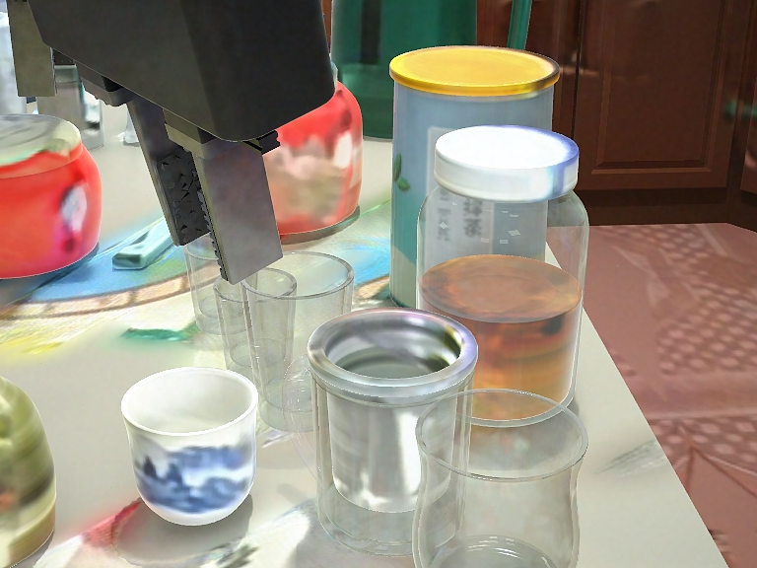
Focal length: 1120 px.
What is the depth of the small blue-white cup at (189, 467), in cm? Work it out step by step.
Physical span: about 7.7 cm
Opposite edges: (189, 366), (189, 525)
Span in pixels = 525 - 366 = 159 px
Distance from the camera = focal length * physical span / span in pixels = 1120 * 7.7 / 159 = 54.2 cm
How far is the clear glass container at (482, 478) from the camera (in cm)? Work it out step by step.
Physical span: about 6.2 cm
Opposite edges: (421, 478), (578, 478)
Span in pixels = 578 - 421 = 157 px
Distance from the camera = focal length * physical span / span in pixels = 1120 * 6.2 / 157 = 44.2 cm
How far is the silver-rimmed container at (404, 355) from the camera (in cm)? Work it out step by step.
Physical span: about 7.4 cm
Opposite edges: (307, 355), (478, 355)
Span in pixels = 478 - 307 = 171 px
Distance from the camera = focal length * physical span / span in pixels = 1120 * 7.4 / 171 = 48.5 cm
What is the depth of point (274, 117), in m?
0.335
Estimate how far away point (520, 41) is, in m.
1.028
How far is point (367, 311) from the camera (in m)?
0.525
